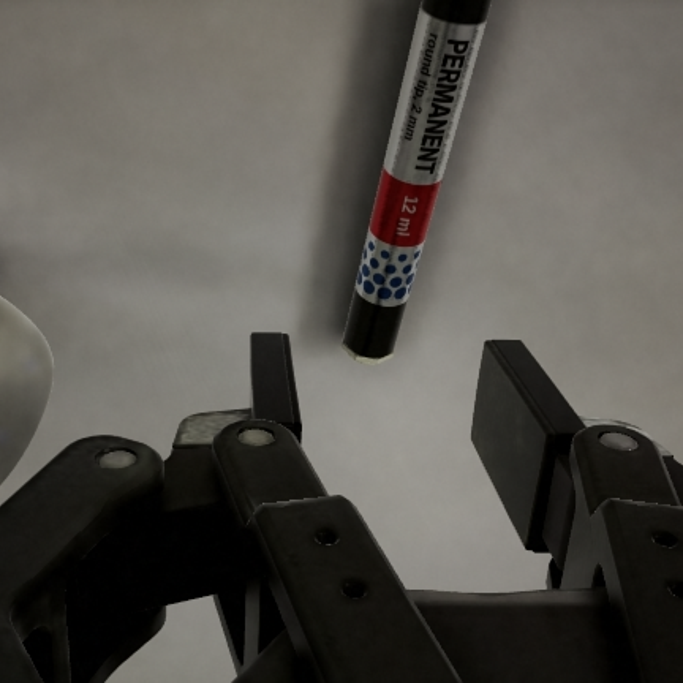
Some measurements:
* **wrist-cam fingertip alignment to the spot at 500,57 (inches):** right: 1.5; up: 2.0
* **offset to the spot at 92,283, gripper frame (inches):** left: 2.7; down: 0.5; forward: 3.7
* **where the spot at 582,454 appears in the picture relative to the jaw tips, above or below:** below
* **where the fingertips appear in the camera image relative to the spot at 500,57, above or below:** below
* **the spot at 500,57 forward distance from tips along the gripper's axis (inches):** 2.9
